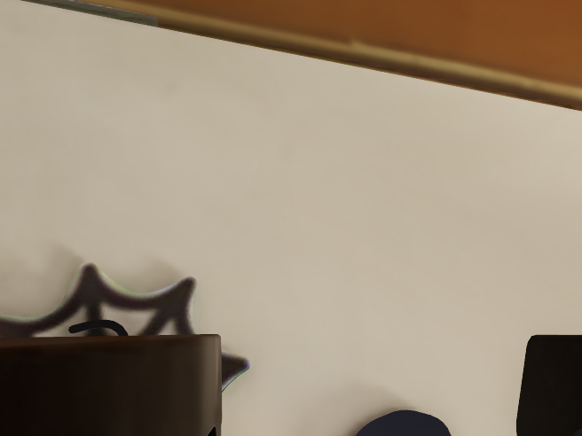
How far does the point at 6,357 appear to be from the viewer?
1.7 cm

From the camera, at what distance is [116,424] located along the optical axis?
0.028 m

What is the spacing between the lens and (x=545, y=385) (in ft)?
0.277

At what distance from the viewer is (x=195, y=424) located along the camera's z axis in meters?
0.055

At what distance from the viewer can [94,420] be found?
0.082 feet

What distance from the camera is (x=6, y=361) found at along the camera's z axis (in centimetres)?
1.7
